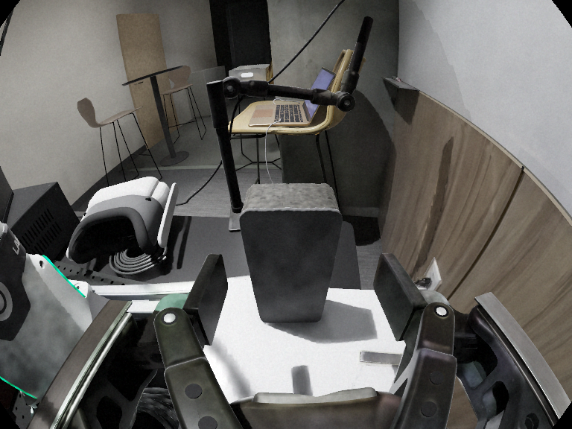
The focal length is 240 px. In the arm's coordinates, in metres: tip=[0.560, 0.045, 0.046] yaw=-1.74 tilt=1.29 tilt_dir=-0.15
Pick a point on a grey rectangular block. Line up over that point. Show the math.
Grey rectangular block: at (294, 274)
Where the gripper would land: (301, 336)
Gap right in the picture ~ -0.004 m
Gap up in the picture ~ 0.012 m
Picture right, in the arm's axes = (cos(yaw), sin(yaw)) = (cos(-1.74), sin(-1.74)) = (-0.168, -0.986)
Picture up, in the arm's axes = (-sin(yaw), cos(yaw)) = (0.986, -0.168)
Move = gap right * picture right + gap up * picture up = -0.004 * (-0.168, -0.986) + 0.012 * (0.986, -0.168) = (0.013, 0.002) m
Goal = tip + move = (0.560, 0.045) + (0.013, 0.002) = (0.573, 0.047) m
Length of the move = sqrt(0.013**2 + 0.002**2) = 0.013 m
Lined up before the move (within 0.02 m)? 0.013 < 0.02, so yes
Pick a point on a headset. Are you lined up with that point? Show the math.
Headset: at (150, 223)
Where the gripper would land: (301, 336)
Gap right in the picture ~ -0.211 m
Gap up in the picture ~ 0.150 m
Picture right, in the arm's axes = (cos(yaw), sin(yaw)) = (cos(-1.74), sin(-1.74)) = (-0.168, -0.986)
Picture up, in the arm's axes = (-sin(yaw), cos(yaw)) = (0.986, -0.168)
Move = gap right * picture right + gap up * picture up = -0.211 * (-0.168, -0.986) + 0.150 * (0.986, -0.168) = (0.183, 0.183) m
Goal = tip + move = (0.560, 0.045) + (0.183, 0.183) = (0.743, 0.228) m
Length of the move = sqrt(0.183**2 + 0.183**2) = 0.259 m
Lined up (within 0.02 m)? 0.259 >= 0.02, so no
